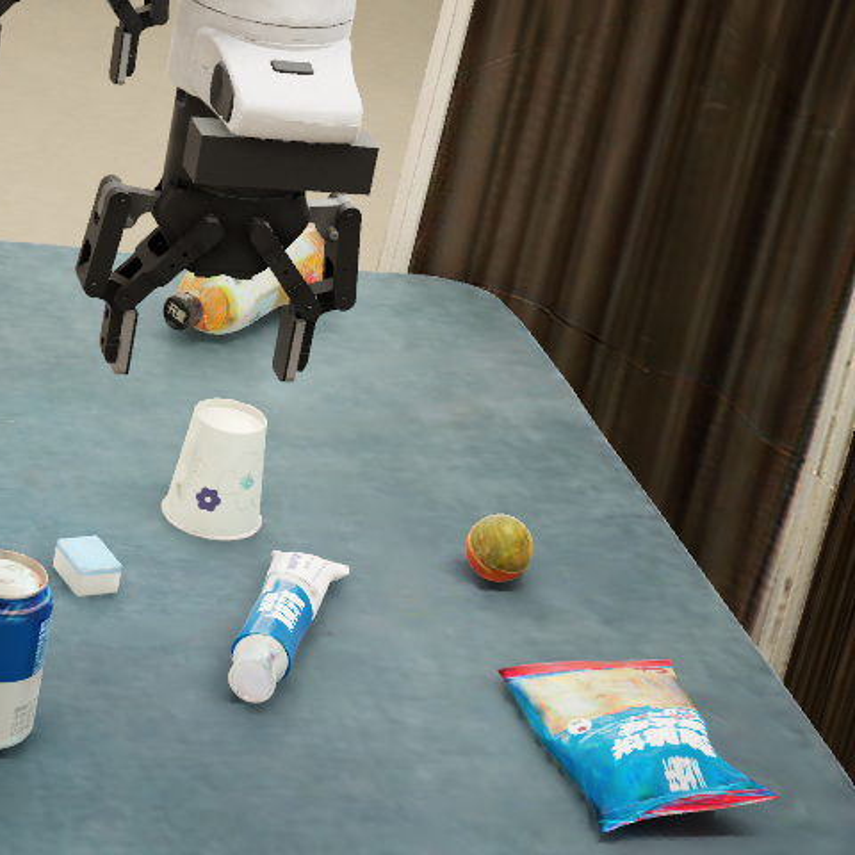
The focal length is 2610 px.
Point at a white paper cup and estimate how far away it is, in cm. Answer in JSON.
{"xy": [200, 501], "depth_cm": 188.0}
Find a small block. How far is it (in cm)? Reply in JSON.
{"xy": [97, 572], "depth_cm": 177.9}
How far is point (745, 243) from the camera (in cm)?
245.1
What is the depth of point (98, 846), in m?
1.533
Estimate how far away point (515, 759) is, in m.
1.694
